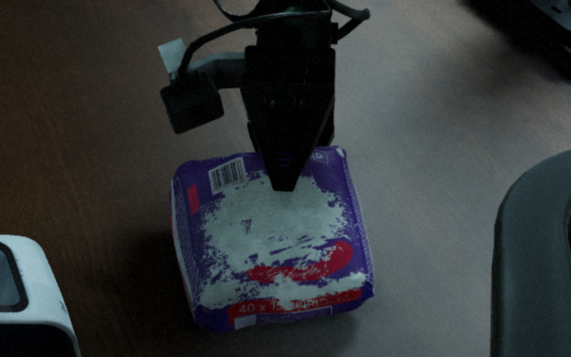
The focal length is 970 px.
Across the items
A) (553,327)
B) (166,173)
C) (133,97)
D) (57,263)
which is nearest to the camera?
(553,327)

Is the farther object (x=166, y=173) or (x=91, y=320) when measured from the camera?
(x=166, y=173)

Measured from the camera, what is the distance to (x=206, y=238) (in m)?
0.674

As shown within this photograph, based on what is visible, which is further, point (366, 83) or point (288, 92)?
point (366, 83)

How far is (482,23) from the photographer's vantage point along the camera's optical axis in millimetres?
1052

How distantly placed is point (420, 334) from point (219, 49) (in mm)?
424

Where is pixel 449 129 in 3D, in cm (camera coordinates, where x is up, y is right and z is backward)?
(4.4, 14.9, -88.6)

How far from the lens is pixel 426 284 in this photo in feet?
2.368

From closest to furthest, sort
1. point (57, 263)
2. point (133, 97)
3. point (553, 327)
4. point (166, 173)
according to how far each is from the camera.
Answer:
point (553, 327), point (57, 263), point (166, 173), point (133, 97)

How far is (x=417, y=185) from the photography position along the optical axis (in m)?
0.818

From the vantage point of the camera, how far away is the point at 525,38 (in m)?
1.028

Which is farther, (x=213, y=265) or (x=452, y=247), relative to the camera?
(x=452, y=247)

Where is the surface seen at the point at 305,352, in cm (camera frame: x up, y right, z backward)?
(-11.8, 1.4, -66.4)

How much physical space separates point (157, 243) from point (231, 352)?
128 millimetres

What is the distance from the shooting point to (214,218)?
2.229 ft

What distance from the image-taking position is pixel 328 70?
71.3 centimetres

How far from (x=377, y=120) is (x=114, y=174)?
247 mm

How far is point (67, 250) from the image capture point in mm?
740

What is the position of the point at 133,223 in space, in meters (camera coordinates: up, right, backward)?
(-0.036, -0.120, -0.768)

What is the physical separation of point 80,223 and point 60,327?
17.0 centimetres

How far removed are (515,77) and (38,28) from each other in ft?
1.610

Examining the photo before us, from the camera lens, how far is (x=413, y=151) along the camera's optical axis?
2.814 ft

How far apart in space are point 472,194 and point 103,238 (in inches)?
11.95
